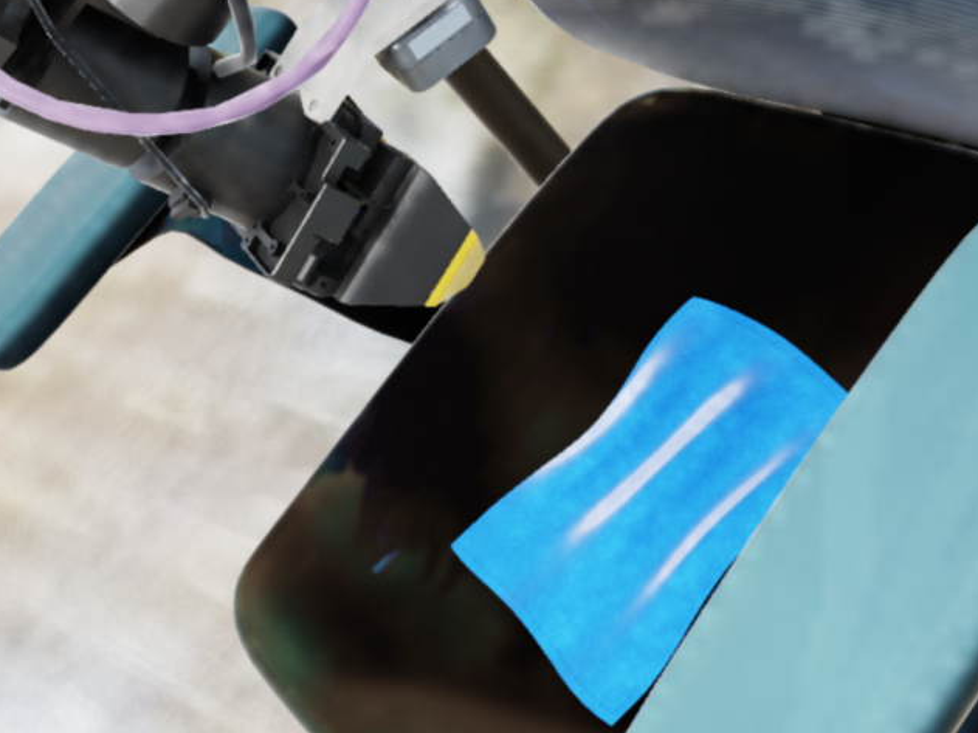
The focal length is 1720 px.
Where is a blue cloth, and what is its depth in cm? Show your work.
Position in the image: (595, 552)
Edges: (532, 635), (804, 353)
Apparent size = √((804 − 532)² + (635 − 353)²) = 392 px
Actual size ≈ 20.0 cm
Depth = focal length × actual size / apparent size = 1720 × 20.0 / 392 = 87.8 cm
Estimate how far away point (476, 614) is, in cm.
89.7
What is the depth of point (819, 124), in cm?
100.6
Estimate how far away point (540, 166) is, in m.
1.520
